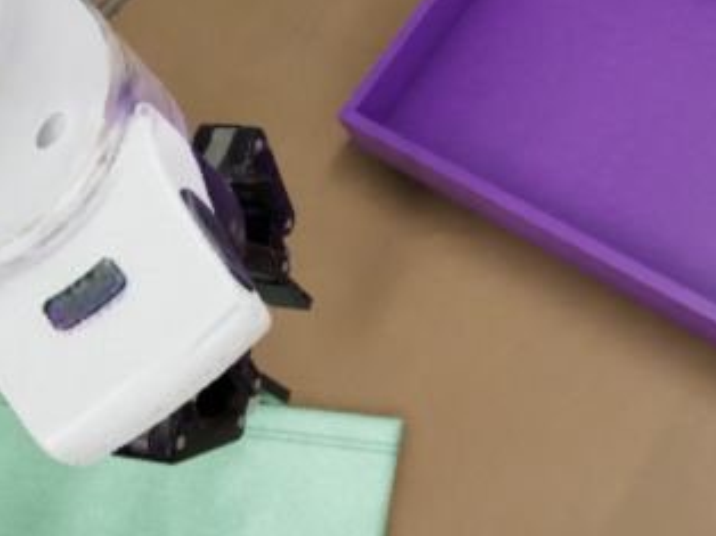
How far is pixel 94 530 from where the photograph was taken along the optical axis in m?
0.545

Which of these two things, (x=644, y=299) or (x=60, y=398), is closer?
(x=60, y=398)

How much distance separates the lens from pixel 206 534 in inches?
20.57

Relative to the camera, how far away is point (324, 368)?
539mm

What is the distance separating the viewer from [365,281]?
0.549 m

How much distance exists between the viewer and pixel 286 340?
21.77 inches

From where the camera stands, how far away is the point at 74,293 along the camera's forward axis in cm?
24.1

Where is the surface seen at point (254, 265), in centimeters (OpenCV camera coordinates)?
(-4.1, -0.1, 38.2)

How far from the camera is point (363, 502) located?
49.9 centimetres

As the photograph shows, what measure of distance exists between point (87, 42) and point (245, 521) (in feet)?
1.114

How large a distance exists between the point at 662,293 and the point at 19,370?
0.312 metres

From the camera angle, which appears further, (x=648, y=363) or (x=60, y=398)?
(x=648, y=363)

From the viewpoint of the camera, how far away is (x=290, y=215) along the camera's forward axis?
42.0cm

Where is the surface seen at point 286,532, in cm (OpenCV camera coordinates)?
(-3.7, 14.1, 50.8)

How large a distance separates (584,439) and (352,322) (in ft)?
0.486

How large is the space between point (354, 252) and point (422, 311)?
0.192 ft
